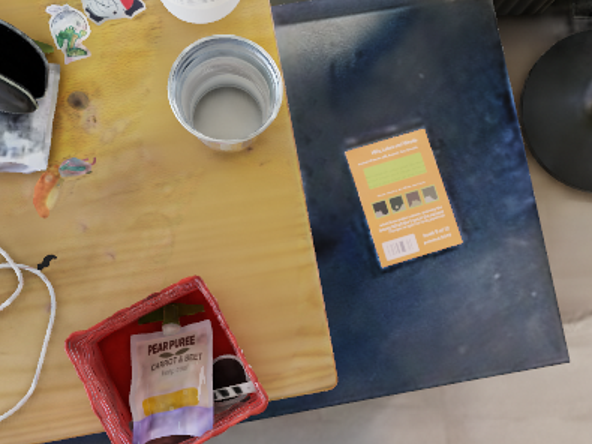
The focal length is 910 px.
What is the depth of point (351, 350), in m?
1.400
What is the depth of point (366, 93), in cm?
147.0
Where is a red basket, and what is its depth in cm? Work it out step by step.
Pixel: (108, 381)
Edges: (94, 412), (235, 336)
Apparent span = sqrt((235 - 94)**2 + (412 - 336)**2) = 160 px
Real span ~ 13.4 cm
Depth = focal length * real span / apparent span = 910 * 13.4 / 160 = 76.2 cm
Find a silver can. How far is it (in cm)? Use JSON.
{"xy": [206, 95], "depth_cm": 90.7}
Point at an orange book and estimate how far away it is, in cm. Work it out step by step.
Pixel: (400, 200)
Edges: (385, 139), (422, 254)
Apparent span = sqrt((422 - 385)**2 + (254 - 139)**2) = 121 px
Real span ~ 19.1 cm
Depth = focal length * real span / apparent span = 910 * 19.1 / 121 = 143.6 cm
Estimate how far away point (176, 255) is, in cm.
88.1
